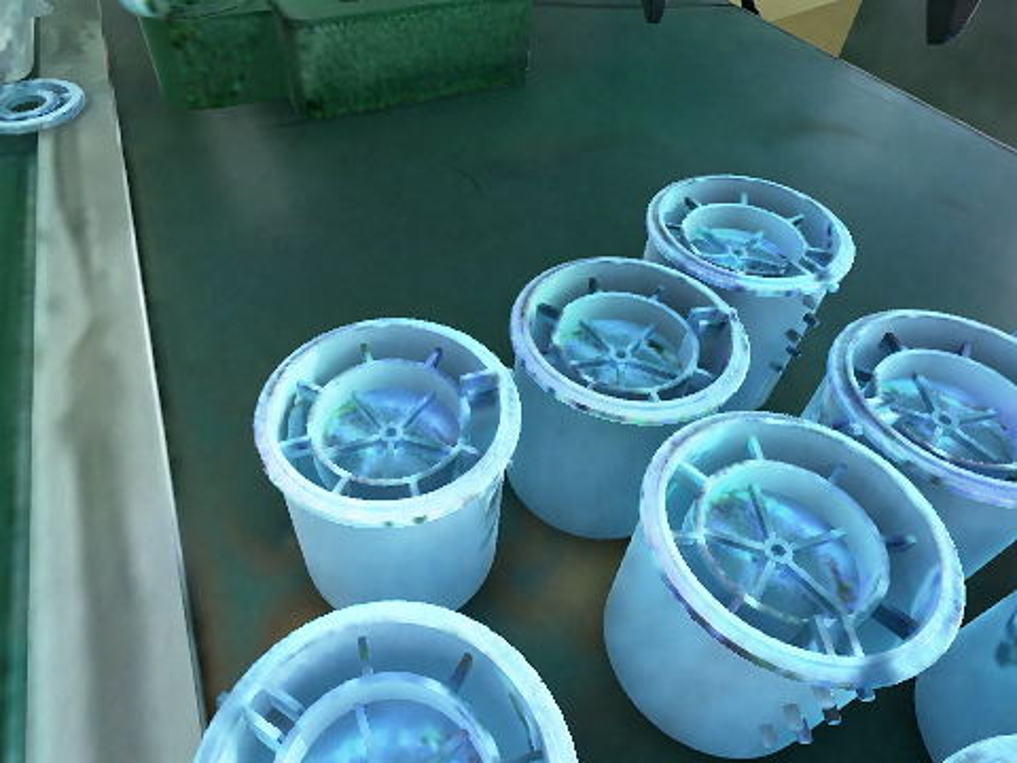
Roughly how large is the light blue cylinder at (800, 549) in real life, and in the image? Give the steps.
True span ≈ 7.2 cm
Opposite edges: (612, 669), (910, 481)
Apparent span = √((910 - 612)² + (669 - 481)²) = 352 px
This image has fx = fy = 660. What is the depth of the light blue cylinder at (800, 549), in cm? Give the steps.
Distance = focal length · true span / apparent span = 660 · 7.2 / 352 = 13.5 cm
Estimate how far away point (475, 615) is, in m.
0.165
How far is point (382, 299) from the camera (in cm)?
24.5
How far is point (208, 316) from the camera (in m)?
0.237
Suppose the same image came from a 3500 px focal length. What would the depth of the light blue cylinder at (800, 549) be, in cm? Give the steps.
Distance = focal length · true span / apparent span = 3500 · 7.2 / 352 = 71.6 cm
